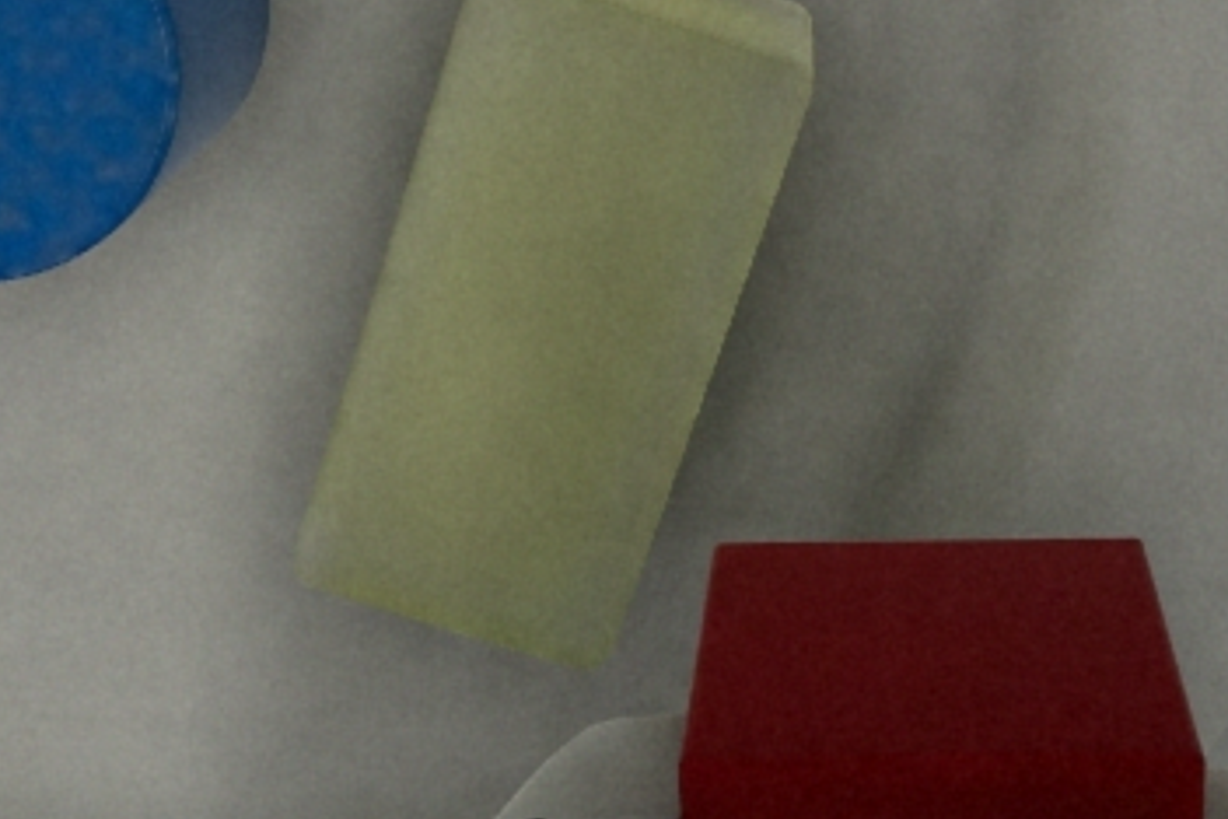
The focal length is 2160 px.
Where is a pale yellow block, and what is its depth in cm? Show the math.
Location: (558, 418)
Endpoints: (388, 239), (724, 342)
Size in the image = √((724 - 388)² + (342 - 239)²) = 351 px
Actual size ≈ 2.0 cm
Depth = focal length × actual size / size in the image = 2160 × 2.0 / 351 = 12.3 cm
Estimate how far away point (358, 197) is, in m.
0.143
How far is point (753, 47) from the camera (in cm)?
12.1
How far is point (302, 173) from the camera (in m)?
0.143
